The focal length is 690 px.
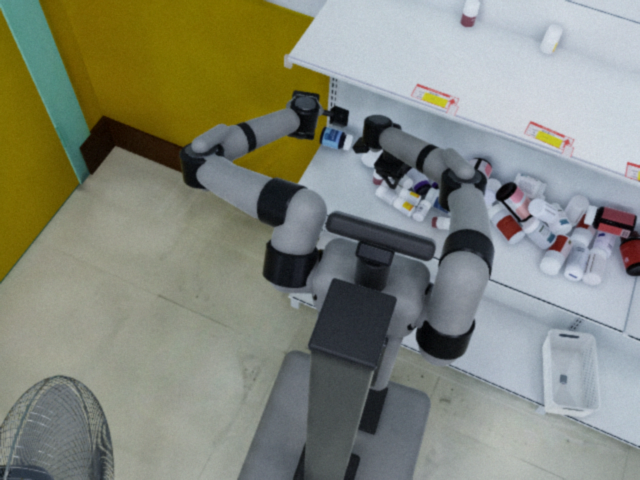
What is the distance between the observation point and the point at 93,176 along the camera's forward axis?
2.697 metres

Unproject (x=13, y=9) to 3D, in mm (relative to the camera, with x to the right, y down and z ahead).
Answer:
(-882, -663, 1988)

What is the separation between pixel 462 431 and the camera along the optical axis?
222.6 centimetres

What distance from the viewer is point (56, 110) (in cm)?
235.2

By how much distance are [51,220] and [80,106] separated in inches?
17.45

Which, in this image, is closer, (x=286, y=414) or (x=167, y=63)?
(x=286, y=414)

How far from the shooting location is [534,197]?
70.67 inches

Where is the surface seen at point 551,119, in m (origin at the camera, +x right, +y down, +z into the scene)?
(0.453, -0.236, 1.351)

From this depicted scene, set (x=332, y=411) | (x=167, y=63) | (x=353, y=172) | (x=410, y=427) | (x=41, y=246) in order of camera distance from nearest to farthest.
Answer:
(x=332, y=411), (x=353, y=172), (x=410, y=427), (x=167, y=63), (x=41, y=246)

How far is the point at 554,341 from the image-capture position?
2.236 m

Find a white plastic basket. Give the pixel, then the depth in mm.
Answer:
(567, 352), 2253 mm

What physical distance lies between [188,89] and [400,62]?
3.454 feet

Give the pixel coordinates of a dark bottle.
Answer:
[335, 141]

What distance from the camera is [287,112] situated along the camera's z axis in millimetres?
1479

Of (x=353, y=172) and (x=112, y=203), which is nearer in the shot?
(x=353, y=172)

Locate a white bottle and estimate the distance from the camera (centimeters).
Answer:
[593,271], 170.7 centimeters

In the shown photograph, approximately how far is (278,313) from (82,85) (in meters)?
1.066

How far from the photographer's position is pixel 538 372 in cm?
221.8

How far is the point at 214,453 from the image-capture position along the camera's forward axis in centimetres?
216.5

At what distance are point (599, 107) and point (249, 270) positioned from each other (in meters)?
1.441
